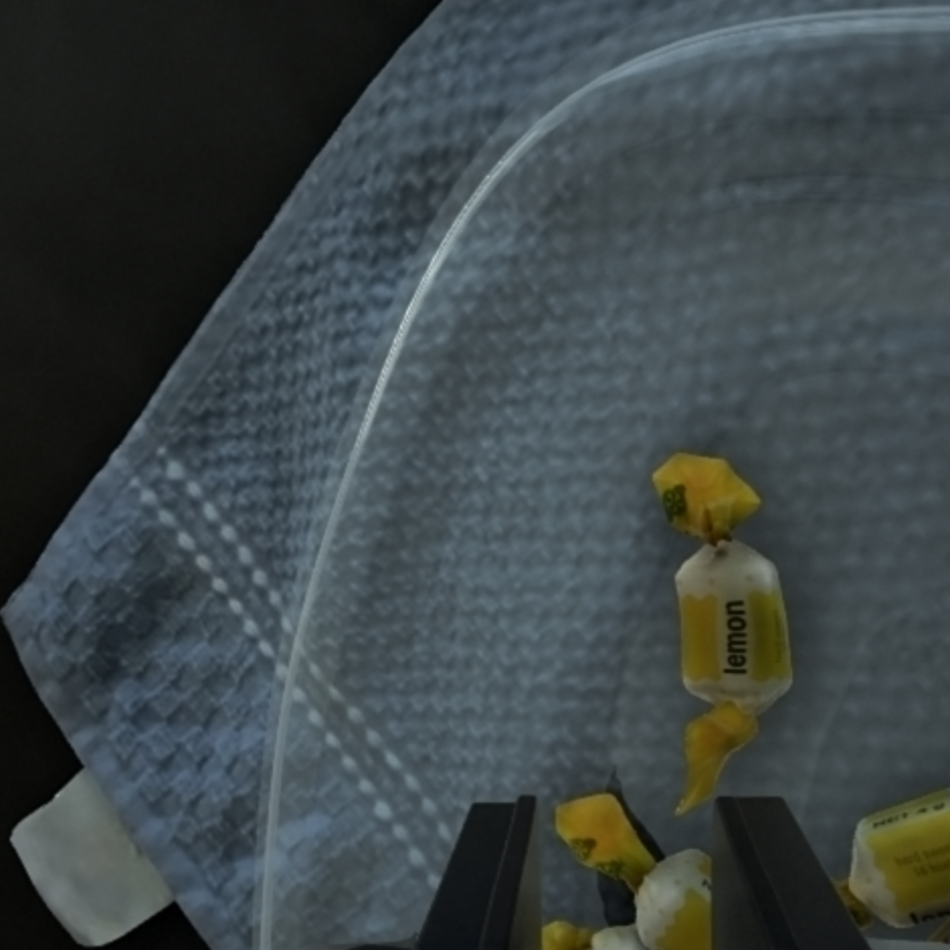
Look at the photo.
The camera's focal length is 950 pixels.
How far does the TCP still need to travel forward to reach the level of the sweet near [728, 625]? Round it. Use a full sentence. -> Looking down the gripper's axis, the fingertips are behind the sweet near [728, 625] by 4 cm.
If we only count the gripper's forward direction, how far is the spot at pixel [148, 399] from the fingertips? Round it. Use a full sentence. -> Moving straight along its axis, the tool tip reaches the level of the spot at pixel [148, 399] after 10 cm.
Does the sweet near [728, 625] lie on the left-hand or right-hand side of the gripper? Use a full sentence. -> Relative to the gripper, the sweet near [728, 625] is on the right.
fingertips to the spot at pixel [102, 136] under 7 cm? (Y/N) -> N.
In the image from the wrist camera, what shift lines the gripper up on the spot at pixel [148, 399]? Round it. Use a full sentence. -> Aligning the claw with the spot at pixel [148, 399] in the gripper's own frame takes 9 cm left and 6 cm up.
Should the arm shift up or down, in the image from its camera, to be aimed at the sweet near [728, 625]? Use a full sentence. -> In this camera frame, the fingers aim at the sweet near [728, 625] once they move up.
